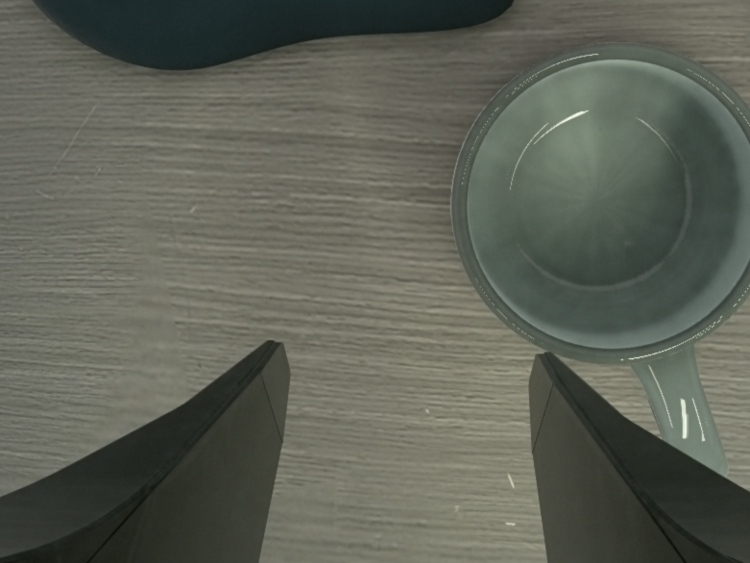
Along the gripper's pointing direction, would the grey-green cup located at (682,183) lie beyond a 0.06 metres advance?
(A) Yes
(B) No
A
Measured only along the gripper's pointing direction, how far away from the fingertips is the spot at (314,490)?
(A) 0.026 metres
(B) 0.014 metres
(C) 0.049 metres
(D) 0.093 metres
C
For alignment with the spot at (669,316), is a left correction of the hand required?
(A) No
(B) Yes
A
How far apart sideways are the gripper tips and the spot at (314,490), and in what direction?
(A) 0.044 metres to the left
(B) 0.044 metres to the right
A
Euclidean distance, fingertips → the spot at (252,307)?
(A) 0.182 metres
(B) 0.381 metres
A
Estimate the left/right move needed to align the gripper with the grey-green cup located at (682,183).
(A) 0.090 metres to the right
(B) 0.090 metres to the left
A
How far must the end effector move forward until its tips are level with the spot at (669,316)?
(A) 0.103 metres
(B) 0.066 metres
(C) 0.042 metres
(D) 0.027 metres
B
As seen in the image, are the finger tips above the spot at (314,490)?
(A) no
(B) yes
B
